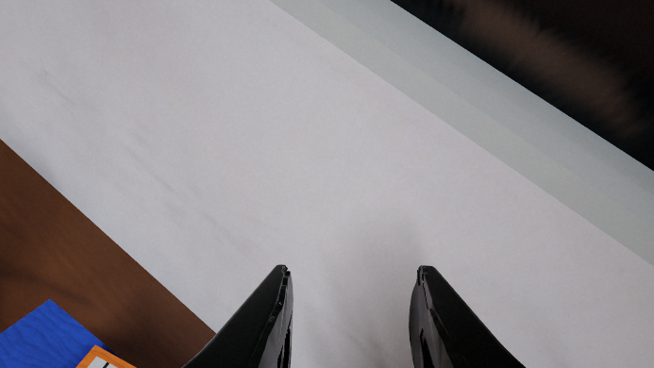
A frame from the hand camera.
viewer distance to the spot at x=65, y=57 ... 39.6 centimetres
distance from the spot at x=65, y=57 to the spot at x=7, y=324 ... 25.4 centimetres
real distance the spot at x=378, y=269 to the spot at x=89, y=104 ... 31.9 centimetres
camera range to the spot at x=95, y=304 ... 43.3 centimetres
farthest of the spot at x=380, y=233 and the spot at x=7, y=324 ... the spot at x=7, y=324
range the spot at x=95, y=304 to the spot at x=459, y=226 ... 37.3 centimetres
